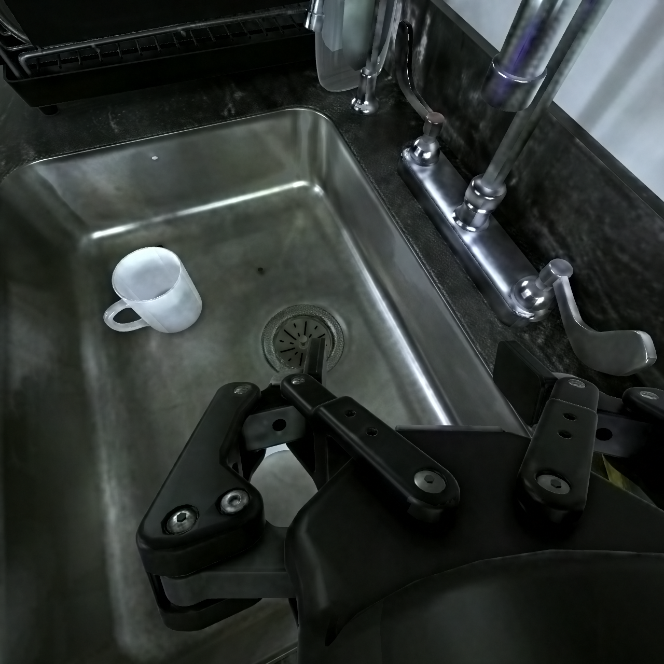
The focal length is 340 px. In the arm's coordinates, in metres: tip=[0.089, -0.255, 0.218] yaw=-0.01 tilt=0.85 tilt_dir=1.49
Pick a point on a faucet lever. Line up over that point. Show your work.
Faucet lever: pixel (602, 358)
Where the gripper would land: (353, 432)
Error right in the picture ≈ 0.143 m
Error up in the picture ≈ 0.018 m
Picture right, in the arm's axes = (cos(yaw), sin(yaw)) = (cos(-0.01), sin(-0.01)) = (1.000, -0.010)
Picture up, in the arm's axes = (-sin(yaw), cos(yaw)) = (0.010, 1.000)
Move = error right × picture right + error up × picture up = 0.143 × (1.000, -0.010) + 0.018 × (0.010, 1.000) = (0.143, 0.017) m
New position = tip + move = (0.089, -0.255) + (0.143, 0.017) = (0.232, -0.238) m
Length of the move = √(0.143² + 0.017²) = 0.144 m
Lined up before the move (within 0.02 m)? 0.144 ≥ 0.02, so no
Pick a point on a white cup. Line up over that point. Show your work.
White cup: pixel (147, 289)
Where the gripper would land: (353, 432)
Error right in the picture ≈ -0.279 m
Error up in the picture ≈ 0.172 m
Picture right, in the arm's axes = (cos(yaw), sin(yaw)) = (cos(-0.01), sin(-0.01)) = (1.000, -0.010)
Picture up, in the arm's axes = (-sin(yaw), cos(yaw)) = (0.010, 1.000)
Move = error right × picture right + error up × picture up = -0.279 × (1.000, -0.010) + 0.172 × (0.010, 1.000) = (-0.277, 0.175) m
New position = tip + move = (0.089, -0.255) + (-0.277, 0.175) = (-0.188, -0.080) m
Length of the move = √((-0.277)² + 0.175²) = 0.328 m
Lined up before the move (within 0.02 m)? 0.328 ≥ 0.02, so no
